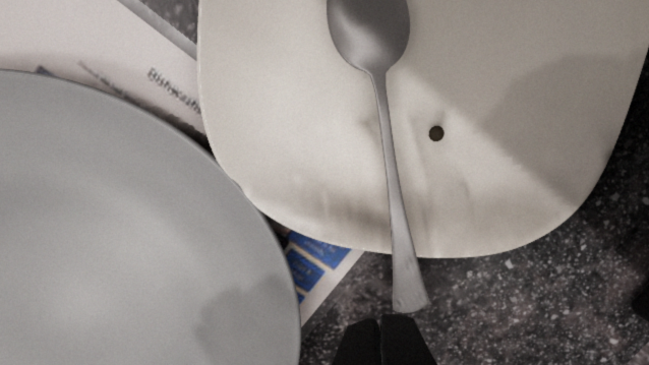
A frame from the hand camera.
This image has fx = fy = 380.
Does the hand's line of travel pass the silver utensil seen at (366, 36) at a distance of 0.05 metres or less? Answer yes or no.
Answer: no
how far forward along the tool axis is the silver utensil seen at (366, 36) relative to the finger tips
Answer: 87 millimetres
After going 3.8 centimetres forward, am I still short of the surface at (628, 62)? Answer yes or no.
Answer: yes
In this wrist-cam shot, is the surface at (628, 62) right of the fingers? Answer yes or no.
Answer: yes
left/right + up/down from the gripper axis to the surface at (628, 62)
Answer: right by 127 millimetres / up by 84 millimetres
